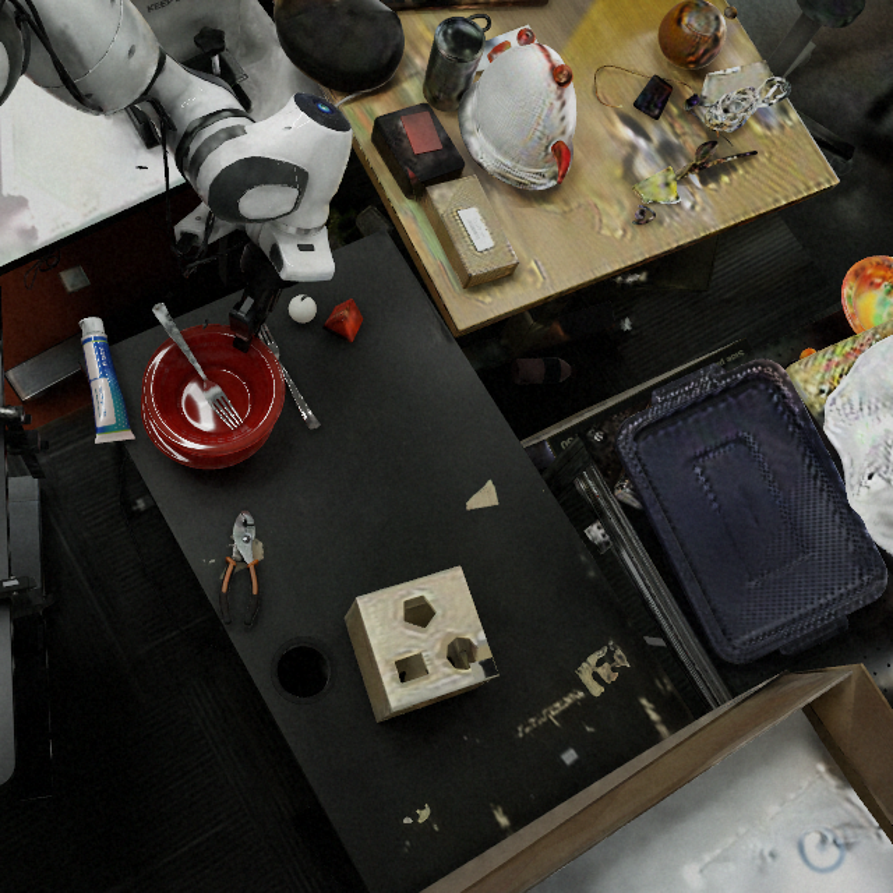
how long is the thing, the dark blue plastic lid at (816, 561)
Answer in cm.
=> Estimated 40 centimeters.
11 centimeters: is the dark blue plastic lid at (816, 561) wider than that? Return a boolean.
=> True
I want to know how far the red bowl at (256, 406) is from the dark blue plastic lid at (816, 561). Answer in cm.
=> ~78 centimeters
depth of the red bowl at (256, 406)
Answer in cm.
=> Its depth is about 138 centimeters.
